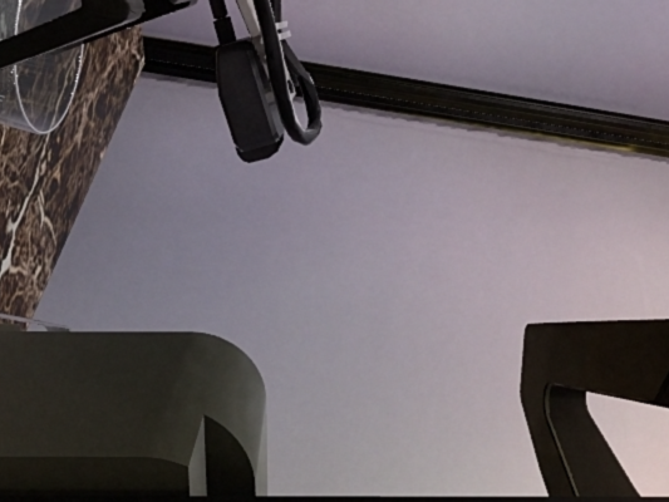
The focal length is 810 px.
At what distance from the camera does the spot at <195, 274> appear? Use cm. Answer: 75.5 cm
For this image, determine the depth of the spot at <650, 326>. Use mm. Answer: 95 mm
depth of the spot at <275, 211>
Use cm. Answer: 81.8 cm
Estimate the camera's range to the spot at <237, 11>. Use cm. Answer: 87.9 cm
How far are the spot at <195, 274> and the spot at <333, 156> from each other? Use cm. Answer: 21.9 cm
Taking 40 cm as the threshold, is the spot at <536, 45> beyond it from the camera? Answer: Yes
